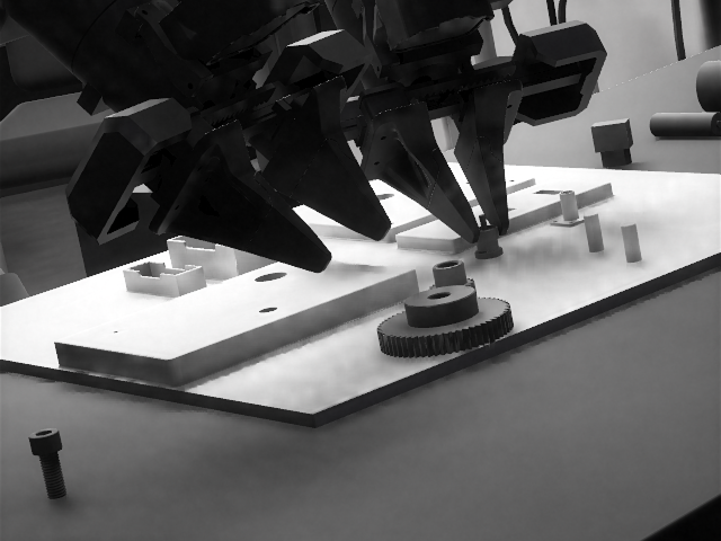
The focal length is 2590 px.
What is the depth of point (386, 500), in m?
0.994
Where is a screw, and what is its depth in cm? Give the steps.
Pixel: (56, 486)
Edge pixels: (42, 429), (57, 498)
Size in the image = sqrt((57 - 42)^2 + (498 - 429)^2) = 71 px
True size: about 2.9 cm
Depth = focal length * true size / size in the image = 2590 * 2.9 / 71 = 105.8 cm
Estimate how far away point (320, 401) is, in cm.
112.6
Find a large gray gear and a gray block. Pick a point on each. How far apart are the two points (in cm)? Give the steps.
Large gray gear: pixel (464, 322), depth: about 117.3 cm
Gray block: pixel (615, 148), depth: about 153.2 cm
Offset across the image: about 14.2 cm
Depth offset = 153.2 - 117.3 = 35.9 cm
Straight-line distance = sqrt(offset across the image^2 + depth offset^2) = sqrt(14.2^2 + 35.9^2) = 38.6 cm
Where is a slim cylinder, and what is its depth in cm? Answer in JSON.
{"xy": [696, 124], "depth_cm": 156.8}
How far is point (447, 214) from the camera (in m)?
1.337
